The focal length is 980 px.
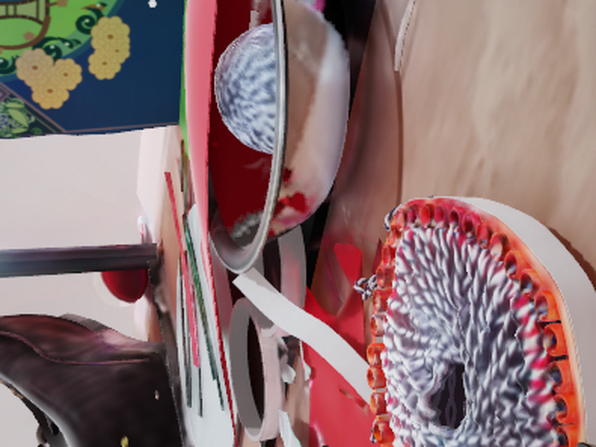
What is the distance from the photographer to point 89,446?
76.0cm

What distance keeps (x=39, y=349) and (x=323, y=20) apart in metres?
0.560

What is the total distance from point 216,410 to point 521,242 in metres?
0.462

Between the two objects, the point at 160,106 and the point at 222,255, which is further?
the point at 160,106

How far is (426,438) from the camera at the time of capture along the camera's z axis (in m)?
0.312

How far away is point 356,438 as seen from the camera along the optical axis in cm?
43.9

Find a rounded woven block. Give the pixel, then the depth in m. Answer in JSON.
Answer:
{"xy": [477, 301], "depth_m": 0.282}

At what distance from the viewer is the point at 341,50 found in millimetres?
397

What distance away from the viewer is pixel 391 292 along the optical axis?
349 millimetres

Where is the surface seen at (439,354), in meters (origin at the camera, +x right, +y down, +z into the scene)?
(0.045, 0.041, 0.309)

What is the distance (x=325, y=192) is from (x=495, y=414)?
0.562ft

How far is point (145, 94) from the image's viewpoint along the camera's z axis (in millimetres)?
765

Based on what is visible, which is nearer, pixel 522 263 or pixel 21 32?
pixel 522 263

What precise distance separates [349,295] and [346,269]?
0.012m

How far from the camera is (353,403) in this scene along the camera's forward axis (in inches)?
17.31

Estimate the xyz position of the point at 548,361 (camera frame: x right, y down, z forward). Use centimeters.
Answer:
(6.5, 3.6, 25.3)

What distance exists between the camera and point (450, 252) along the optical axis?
30.1cm

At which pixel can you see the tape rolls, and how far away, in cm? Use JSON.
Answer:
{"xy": [278, 393], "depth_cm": 52.2}
